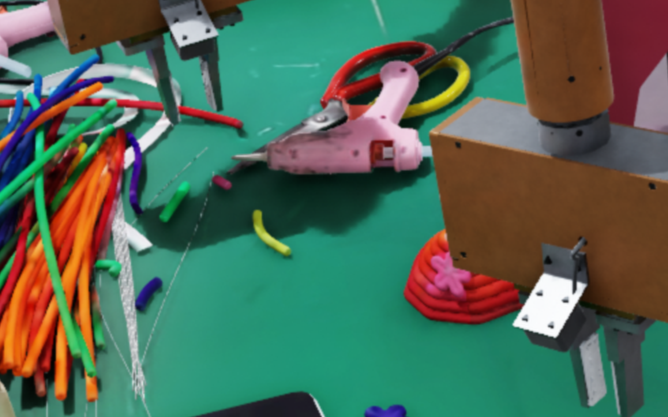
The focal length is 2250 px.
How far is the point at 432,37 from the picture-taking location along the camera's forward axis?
1721mm

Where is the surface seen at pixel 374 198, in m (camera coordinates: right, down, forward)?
(0.027, -0.007, 1.536)

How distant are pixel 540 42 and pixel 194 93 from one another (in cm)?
63.2

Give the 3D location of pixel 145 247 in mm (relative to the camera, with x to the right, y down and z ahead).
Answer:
(-126, 26, 1506)

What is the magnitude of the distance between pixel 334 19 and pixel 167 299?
38.3 cm

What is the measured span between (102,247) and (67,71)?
0.247 meters

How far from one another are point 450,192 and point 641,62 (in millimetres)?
1193

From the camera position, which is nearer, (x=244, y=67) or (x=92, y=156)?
(x=92, y=156)

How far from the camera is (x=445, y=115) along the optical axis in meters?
1.620

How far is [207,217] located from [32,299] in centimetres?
15.7

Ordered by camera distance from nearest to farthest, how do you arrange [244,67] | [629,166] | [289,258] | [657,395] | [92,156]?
[629,166], [657,395], [289,258], [92,156], [244,67]

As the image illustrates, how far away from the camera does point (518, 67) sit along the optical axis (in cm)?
166.8

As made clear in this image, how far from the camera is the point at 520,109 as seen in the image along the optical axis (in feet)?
3.847

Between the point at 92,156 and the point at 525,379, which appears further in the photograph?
the point at 92,156

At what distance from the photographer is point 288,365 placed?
138.3 cm

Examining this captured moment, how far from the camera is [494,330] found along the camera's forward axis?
54.82 inches

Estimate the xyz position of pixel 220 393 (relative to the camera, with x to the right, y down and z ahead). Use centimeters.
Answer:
(-6.9, 11.2, 136.7)

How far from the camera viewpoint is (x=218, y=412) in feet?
4.368

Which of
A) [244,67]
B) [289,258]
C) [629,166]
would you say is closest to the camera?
[629,166]

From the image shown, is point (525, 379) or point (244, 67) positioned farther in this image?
point (244, 67)

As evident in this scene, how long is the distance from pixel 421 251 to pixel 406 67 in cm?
21.7

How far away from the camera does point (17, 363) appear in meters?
1.366

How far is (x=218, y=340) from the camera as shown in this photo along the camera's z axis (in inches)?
55.66
